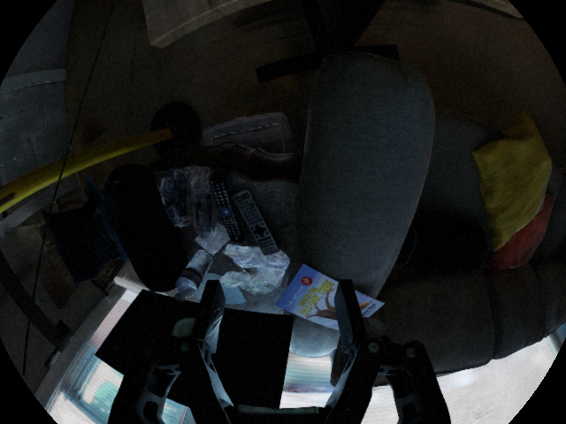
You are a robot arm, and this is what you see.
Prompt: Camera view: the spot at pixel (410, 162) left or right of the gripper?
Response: right

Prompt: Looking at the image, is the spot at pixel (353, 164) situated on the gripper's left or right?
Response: right

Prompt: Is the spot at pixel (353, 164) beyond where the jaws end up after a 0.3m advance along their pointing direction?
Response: no

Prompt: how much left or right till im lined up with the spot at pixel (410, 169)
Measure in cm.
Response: 22.9cm to the right

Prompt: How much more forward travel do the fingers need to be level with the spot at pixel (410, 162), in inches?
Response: around 9.3in

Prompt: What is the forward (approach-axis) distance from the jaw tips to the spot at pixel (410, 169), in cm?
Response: around 23.5cm

